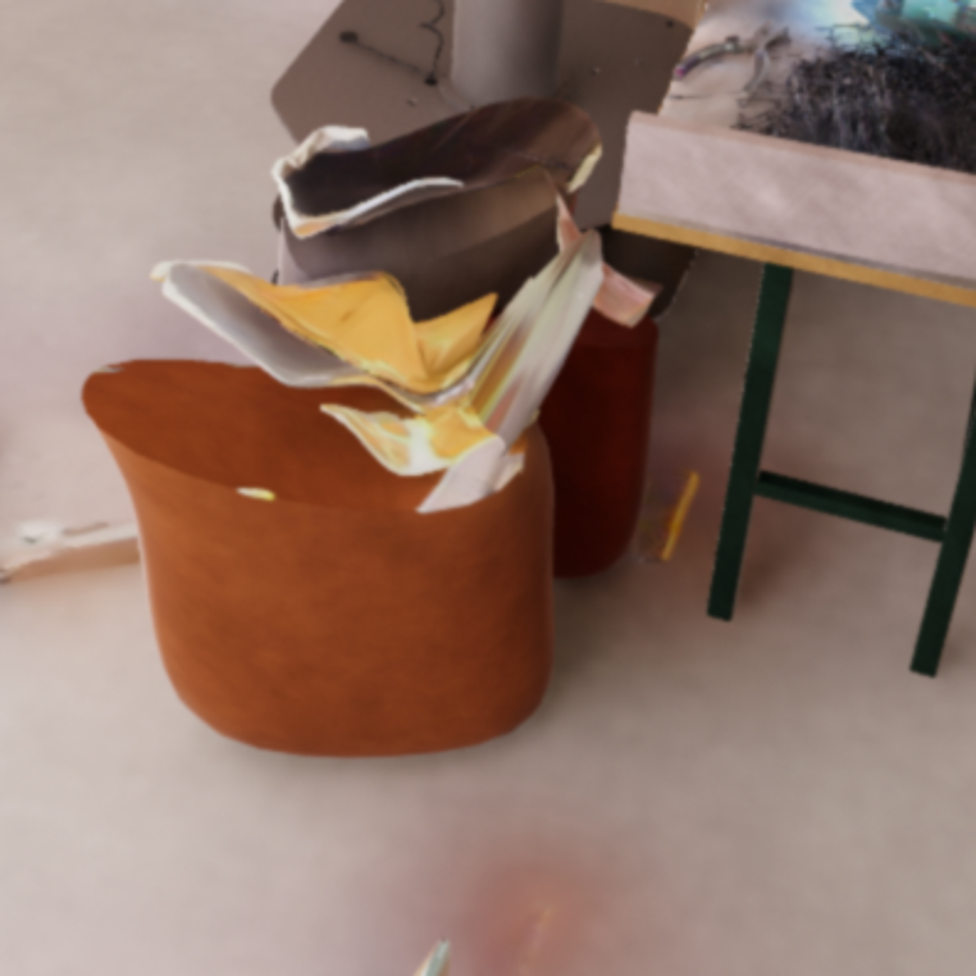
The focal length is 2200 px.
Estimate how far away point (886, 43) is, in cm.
265.4
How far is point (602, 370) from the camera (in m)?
2.705
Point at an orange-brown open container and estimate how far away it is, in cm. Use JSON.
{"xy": [343, 560], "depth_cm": 243.7}
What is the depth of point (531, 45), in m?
3.097
